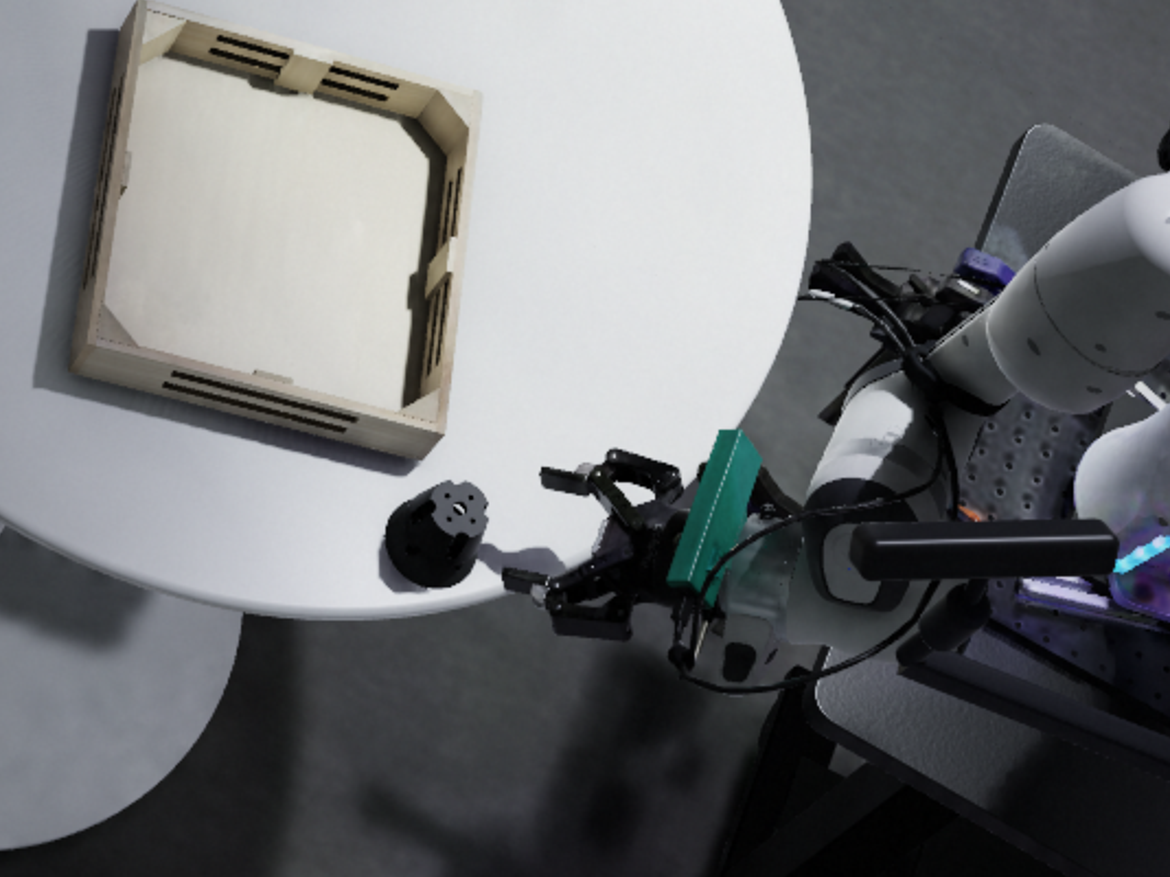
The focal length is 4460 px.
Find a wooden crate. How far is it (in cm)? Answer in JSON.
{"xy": [320, 299], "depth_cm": 340.0}
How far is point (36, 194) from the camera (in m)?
3.351
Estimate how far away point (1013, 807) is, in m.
3.441
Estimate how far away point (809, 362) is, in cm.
483.4
